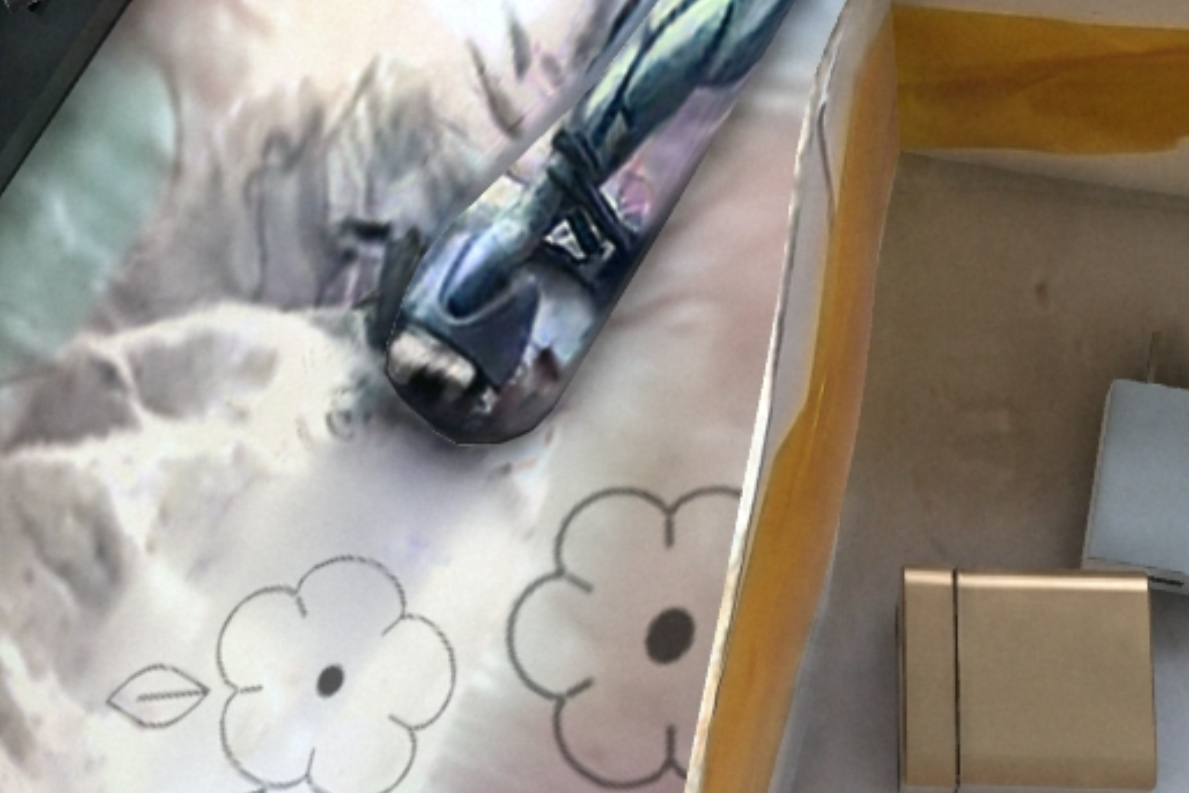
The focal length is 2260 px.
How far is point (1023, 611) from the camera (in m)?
0.473
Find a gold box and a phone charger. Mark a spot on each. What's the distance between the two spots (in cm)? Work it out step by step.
Gold box: at (1067, 701), depth ≈ 46.6 cm
Phone charger: at (1176, 440), depth ≈ 50.4 cm
Offset across the image ≈ 6.2 cm
Depth offset = 50.4 - 46.6 = 3.8 cm
Distance = √(offset across the image² + depth offset²) = √(6.2² + 3.8²) = 7.3 cm
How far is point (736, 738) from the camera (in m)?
0.423
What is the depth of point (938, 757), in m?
0.466
